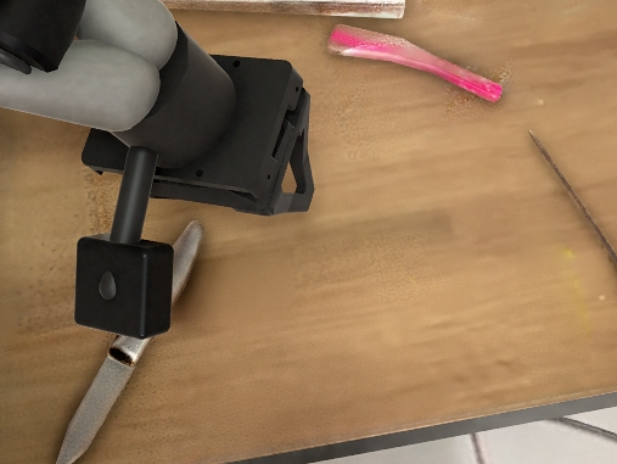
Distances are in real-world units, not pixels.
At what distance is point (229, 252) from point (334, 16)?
0.206 metres

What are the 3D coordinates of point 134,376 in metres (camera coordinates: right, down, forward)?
(-0.112, 0.094, 0.711)

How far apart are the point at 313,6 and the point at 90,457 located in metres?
0.361

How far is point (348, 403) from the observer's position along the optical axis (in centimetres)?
70.8

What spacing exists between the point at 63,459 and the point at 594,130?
1.417 ft

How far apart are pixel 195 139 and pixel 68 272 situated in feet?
0.895

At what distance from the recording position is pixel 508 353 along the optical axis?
2.378 ft

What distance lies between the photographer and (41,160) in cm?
77.2

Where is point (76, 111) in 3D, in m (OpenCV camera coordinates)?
(-0.097, -0.050, 0.459)

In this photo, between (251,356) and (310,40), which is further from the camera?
(310,40)

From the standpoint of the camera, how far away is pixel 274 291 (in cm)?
73.7

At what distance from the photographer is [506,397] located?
28.07 inches

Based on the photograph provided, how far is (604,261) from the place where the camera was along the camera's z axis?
0.754 metres

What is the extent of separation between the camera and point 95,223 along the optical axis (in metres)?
0.753

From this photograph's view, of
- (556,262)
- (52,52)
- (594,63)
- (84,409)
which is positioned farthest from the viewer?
(594,63)

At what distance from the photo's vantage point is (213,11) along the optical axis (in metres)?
0.826

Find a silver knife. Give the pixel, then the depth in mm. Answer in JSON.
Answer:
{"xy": [127, 359], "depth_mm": 703}

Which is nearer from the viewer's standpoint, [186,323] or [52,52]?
[52,52]

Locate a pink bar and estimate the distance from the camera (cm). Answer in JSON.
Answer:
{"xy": [382, 49], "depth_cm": 80.6}
